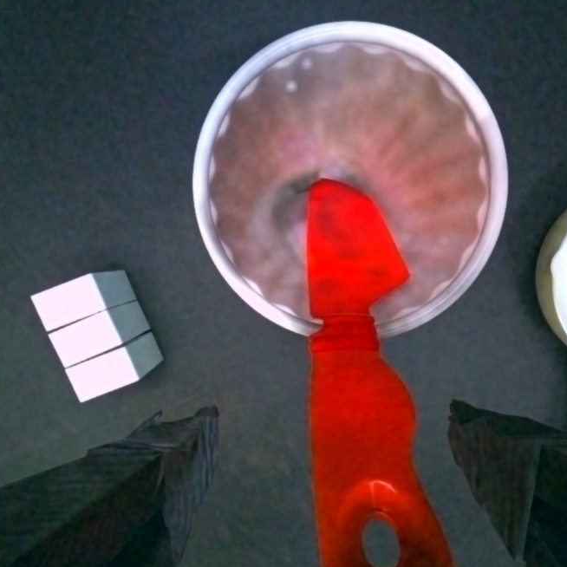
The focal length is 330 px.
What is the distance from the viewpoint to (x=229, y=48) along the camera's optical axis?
20.6cm

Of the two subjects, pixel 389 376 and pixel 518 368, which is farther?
pixel 518 368

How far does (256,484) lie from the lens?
23.4 cm

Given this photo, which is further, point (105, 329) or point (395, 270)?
point (105, 329)

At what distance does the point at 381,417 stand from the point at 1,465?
0.953 ft

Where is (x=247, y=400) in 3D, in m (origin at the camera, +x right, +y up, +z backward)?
(-0.024, -0.081, -0.228)

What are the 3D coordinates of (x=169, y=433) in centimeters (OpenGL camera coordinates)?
(-2.2, -3.0, -6.5)

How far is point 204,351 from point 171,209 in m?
0.097

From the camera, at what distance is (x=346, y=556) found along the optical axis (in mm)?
64

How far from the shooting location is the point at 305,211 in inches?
8.36

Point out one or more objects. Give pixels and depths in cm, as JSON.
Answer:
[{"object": "white sushi slice", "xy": [80, 348], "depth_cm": 19.0}, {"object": "red plastic toy knife", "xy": [346, 396], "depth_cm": 9.0}]

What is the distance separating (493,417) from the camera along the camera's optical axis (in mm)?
65

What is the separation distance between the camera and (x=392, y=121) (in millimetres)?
136

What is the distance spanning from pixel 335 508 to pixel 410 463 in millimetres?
20

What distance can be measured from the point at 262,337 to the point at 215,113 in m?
0.150

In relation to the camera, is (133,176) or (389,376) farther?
(133,176)

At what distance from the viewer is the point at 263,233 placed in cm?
17.4

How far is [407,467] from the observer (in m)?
0.074
